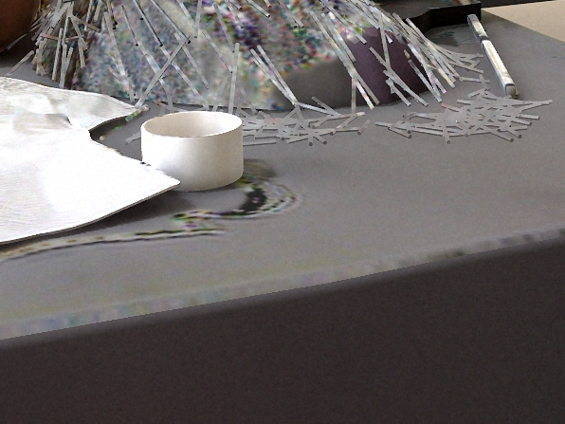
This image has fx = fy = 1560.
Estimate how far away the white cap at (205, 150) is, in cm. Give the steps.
Physical span ≈ 3.7 cm
Opposite edges: (142, 152), (242, 150)
Span in pixels = sqrt((242 - 142)^2 + (152 - 150)^2) = 100 px
Depth = focal length * physical span / span in pixels = 1560 * 3.7 / 100 = 57.7 cm
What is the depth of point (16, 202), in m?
0.559
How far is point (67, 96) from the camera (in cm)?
68.7
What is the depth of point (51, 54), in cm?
74.3
